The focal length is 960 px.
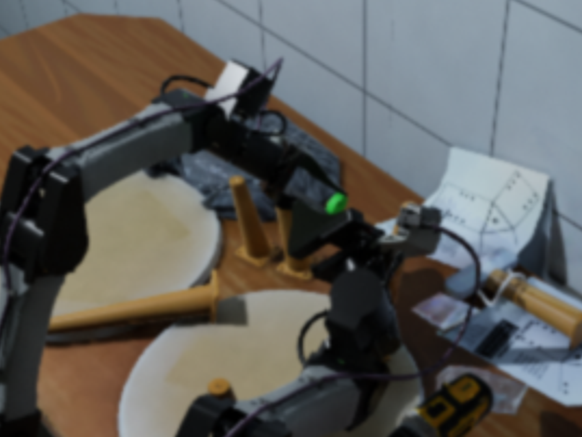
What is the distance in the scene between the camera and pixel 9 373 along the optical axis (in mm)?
1181

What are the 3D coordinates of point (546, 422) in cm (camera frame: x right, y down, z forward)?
(36.8, 29.6, 134.9)

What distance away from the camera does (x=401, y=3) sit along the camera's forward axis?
1.617m

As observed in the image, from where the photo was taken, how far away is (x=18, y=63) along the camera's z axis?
2174 mm

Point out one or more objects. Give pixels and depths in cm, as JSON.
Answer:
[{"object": "short tan leg", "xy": [535, 306], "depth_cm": 147.8}, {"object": "white instruction sheet", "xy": [565, 371], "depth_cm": 141.6}]

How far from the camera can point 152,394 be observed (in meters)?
1.415

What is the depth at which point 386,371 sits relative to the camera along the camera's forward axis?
1.031 meters

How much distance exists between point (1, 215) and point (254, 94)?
367 mm

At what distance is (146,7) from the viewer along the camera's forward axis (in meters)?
2.421

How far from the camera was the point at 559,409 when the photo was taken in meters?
1.366

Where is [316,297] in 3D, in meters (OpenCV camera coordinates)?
(0.043, 0.127, 1.550)

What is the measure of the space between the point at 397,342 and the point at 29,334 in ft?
1.444

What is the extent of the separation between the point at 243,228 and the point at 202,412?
0.765 metres

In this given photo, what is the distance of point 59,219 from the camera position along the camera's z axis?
3.632 feet
